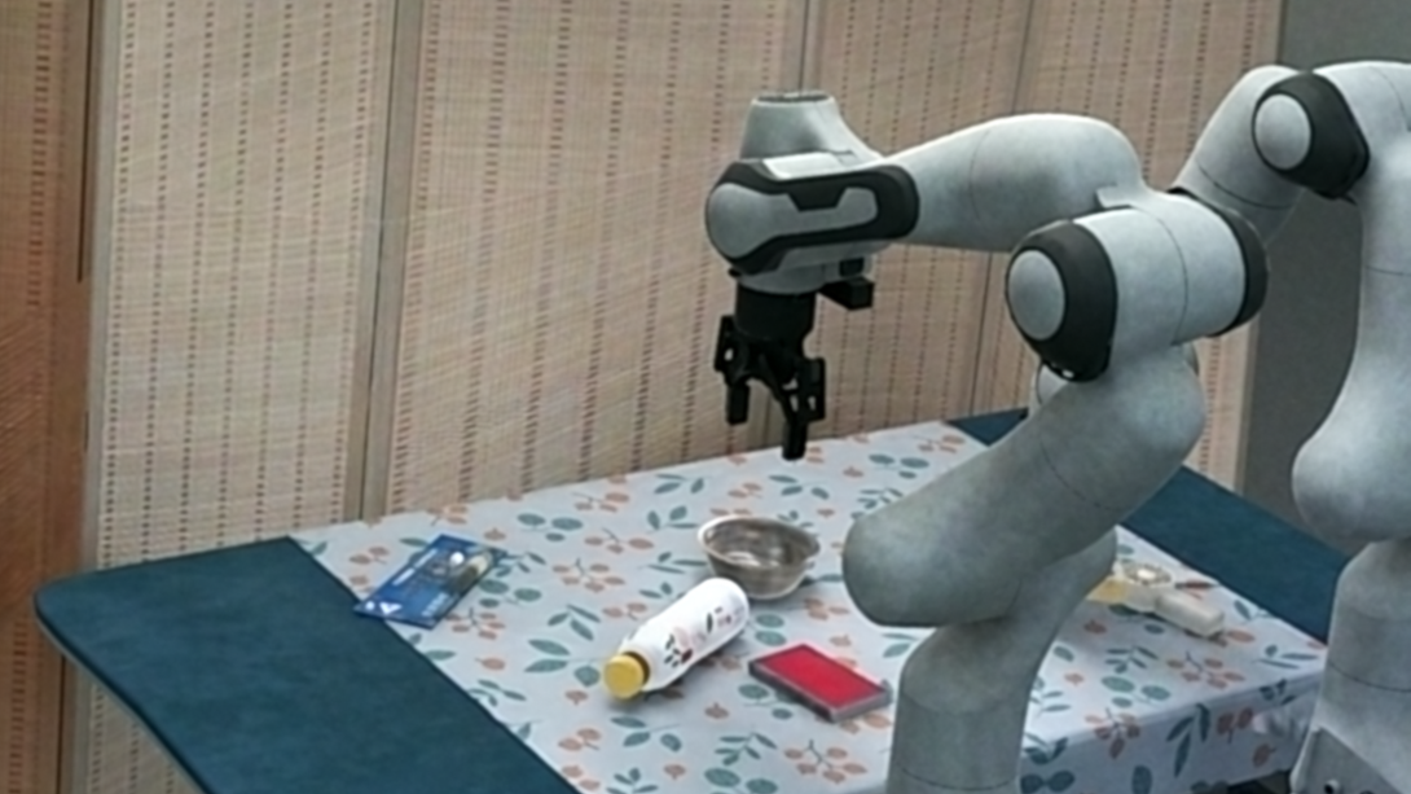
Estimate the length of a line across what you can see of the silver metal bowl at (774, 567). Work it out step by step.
Physical size ≈ 11.5 cm
Edges: (706, 556), (815, 556)
Size in pixels = 815 − 706 = 109 px
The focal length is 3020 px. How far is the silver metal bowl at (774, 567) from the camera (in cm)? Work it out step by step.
Depth = focal length × physical size / size in pixels = 3020 × 11.5 / 109 = 318.6 cm
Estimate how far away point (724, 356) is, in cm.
283.9
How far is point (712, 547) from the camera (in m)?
3.251
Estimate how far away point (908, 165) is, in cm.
245.9
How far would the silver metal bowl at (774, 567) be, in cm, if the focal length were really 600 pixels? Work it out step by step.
Depth = focal length × physical size / size in pixels = 600 × 11.5 / 109 = 63.3 cm
